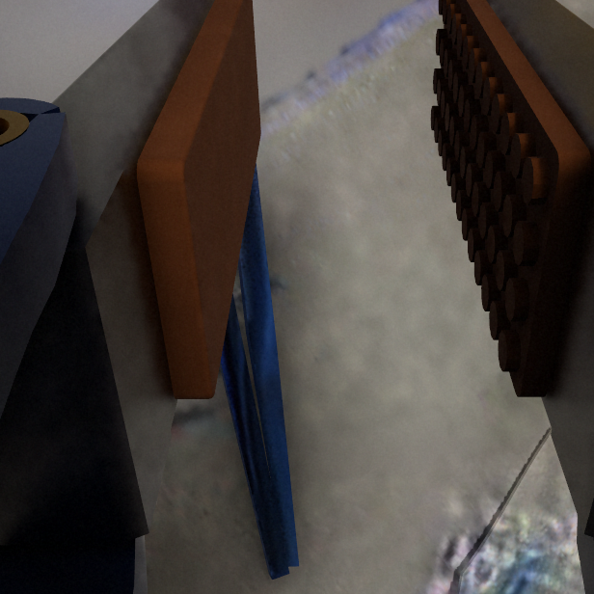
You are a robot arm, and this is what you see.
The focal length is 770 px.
Camera-to-blue tweezers near (281,526) range, in meters? Answer in JSON. Answer: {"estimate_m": 0.169}
What's the distance to the spot at (480,583) from the camera position, in meters? Answer in JSON. Answer: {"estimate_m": 0.180}
Need depth of the spot at (519,58) from the camera. Give it in meters. Answer in JSON. Answer: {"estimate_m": 0.063}
In this photo, does the spot at (247,126) lie less than 0.05 m from the point the shot was taken from? Answer in JSON. Answer: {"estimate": false}
For this image, determine the depth of the spot at (229,90). Give it in meters. Answer in JSON. Answer: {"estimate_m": 0.071}
Can you tell how far the spot at (253,170) is from the camera, in meters? Answer in JSON. Answer: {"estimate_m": 0.091}
